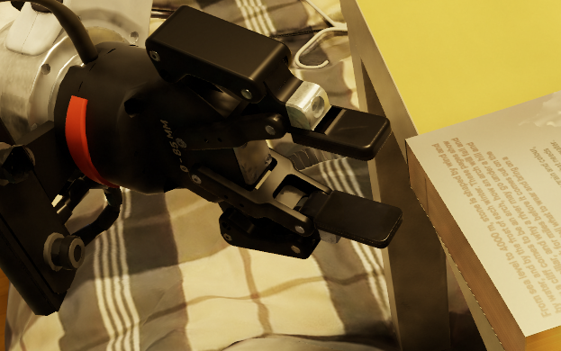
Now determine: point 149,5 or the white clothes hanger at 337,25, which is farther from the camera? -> The white clothes hanger at 337,25, by depth.
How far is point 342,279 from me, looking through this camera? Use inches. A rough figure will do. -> Maybe 33 inches.
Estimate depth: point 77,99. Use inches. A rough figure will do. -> It's roughly 14 inches from the lens.
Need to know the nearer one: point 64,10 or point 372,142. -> Point 372,142 is closest.
